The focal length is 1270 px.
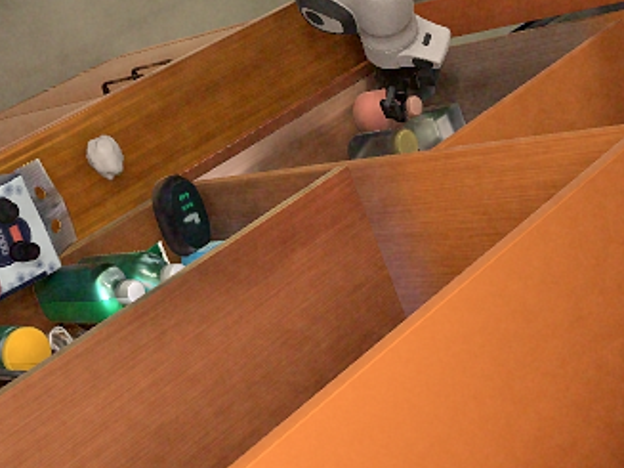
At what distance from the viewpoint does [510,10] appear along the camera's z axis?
2005 millimetres

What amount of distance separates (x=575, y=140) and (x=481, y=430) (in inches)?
16.56

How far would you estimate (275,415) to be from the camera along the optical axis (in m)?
1.538

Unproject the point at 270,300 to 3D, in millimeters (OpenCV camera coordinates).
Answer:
(-51, 81, 1542)

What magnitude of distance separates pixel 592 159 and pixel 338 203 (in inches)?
14.60

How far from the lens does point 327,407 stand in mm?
977

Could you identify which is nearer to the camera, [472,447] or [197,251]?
[472,447]

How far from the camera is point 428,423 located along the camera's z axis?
1.055 meters

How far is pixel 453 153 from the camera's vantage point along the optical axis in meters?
1.515

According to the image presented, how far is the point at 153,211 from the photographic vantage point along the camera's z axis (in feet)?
6.064

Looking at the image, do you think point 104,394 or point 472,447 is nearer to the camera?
point 472,447

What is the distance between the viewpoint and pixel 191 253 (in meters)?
1.859

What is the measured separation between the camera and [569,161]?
140.6 cm

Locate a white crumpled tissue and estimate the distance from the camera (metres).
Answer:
[107, 163], 1.786 metres

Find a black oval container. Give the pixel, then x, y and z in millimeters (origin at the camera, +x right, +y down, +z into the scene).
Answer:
[189, 220], at (-177, -19, 1851)

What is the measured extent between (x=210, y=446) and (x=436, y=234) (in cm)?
38.8

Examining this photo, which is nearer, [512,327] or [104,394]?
[512,327]

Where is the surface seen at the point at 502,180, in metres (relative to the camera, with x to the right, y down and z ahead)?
(0.224, -0.063, 1.483)

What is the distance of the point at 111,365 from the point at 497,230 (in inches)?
19.11
